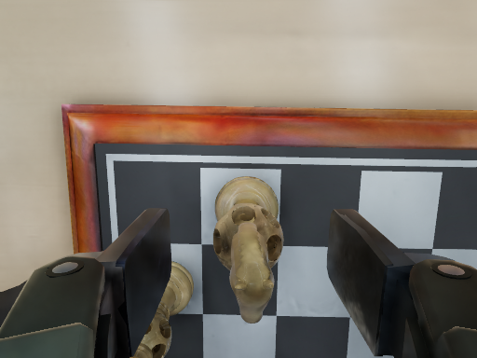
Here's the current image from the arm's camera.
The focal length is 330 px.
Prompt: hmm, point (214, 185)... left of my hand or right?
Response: Easy: left.

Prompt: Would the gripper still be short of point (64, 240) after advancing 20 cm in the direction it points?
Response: no

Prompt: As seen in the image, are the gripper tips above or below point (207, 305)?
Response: The gripper tips appear above point (207, 305) in the image.

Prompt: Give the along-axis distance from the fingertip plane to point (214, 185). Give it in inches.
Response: Looks like 2.4 in.

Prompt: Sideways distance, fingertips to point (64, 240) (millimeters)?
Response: 103 mm to the left.

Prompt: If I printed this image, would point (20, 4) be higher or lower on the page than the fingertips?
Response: In the image, point (20, 4) appears higher than the fingertips.

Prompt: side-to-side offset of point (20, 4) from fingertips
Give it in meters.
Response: Best guess: 0.113 m to the left.

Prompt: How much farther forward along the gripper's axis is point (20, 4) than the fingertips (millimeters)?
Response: Point (20, 4) is 83 mm ahead.

